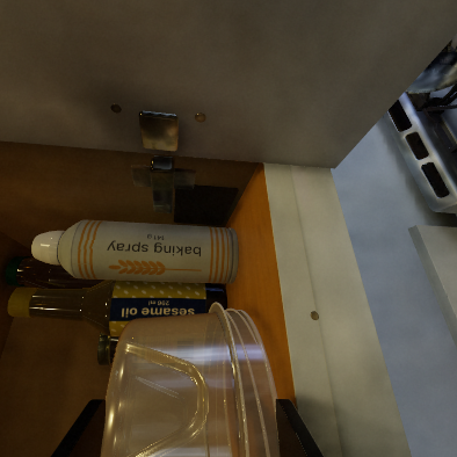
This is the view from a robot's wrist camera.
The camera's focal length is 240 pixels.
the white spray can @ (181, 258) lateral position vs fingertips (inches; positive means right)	-0.5
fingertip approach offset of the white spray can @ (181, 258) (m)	0.098
